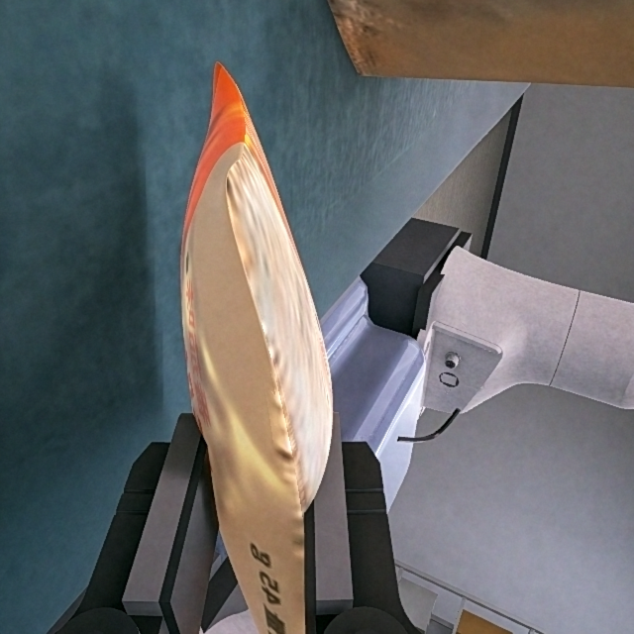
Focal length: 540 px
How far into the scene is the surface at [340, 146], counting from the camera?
approximately 0.282 meters
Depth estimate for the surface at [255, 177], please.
approximately 0.076 meters
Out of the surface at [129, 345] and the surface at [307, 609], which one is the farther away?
the surface at [129, 345]
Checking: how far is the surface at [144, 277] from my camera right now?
approximately 0.175 meters
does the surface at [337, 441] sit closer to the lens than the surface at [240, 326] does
nope
